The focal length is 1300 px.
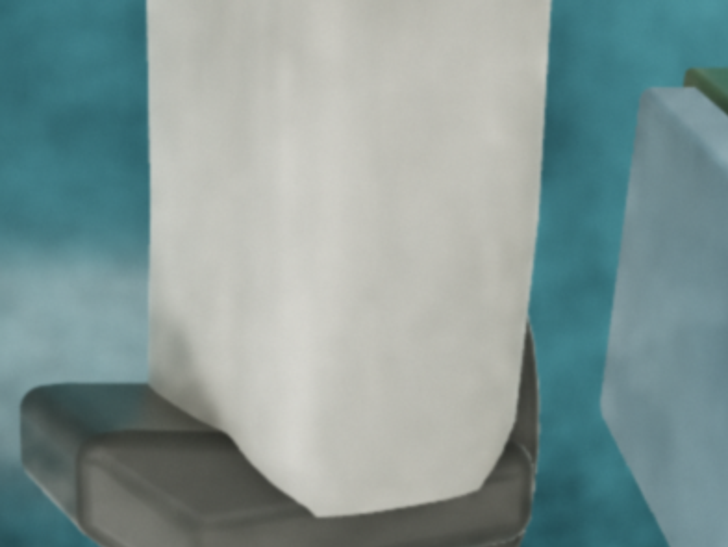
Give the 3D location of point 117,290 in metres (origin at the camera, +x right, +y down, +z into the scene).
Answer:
(-0.030, 0.002, 0.158)

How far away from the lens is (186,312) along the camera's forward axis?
0.099m

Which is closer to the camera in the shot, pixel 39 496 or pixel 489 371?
pixel 489 371

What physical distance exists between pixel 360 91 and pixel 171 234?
0.021 m

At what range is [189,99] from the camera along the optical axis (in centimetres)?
9.6

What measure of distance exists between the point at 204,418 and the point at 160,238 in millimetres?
15

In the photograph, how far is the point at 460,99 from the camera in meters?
0.093

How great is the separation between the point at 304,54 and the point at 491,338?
0.026 m

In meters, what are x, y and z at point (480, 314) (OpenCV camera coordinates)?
(0.009, 0.003, 0.097)

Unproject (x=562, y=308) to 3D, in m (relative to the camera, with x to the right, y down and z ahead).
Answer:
(0.024, 0.004, 0.164)

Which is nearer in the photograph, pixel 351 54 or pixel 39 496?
pixel 351 54

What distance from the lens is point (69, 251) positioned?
15.5 centimetres

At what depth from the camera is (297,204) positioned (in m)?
0.090

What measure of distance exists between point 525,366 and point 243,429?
0.025 metres

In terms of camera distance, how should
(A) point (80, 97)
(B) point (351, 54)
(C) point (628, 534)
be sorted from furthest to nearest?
(C) point (628, 534)
(A) point (80, 97)
(B) point (351, 54)

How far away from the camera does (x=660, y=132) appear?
0.076 m

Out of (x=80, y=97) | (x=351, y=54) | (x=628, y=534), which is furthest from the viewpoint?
(x=628, y=534)

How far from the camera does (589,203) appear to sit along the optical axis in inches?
6.30

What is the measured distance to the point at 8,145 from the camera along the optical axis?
15.0cm

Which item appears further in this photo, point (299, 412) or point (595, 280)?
point (595, 280)

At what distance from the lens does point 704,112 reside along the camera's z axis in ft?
0.246
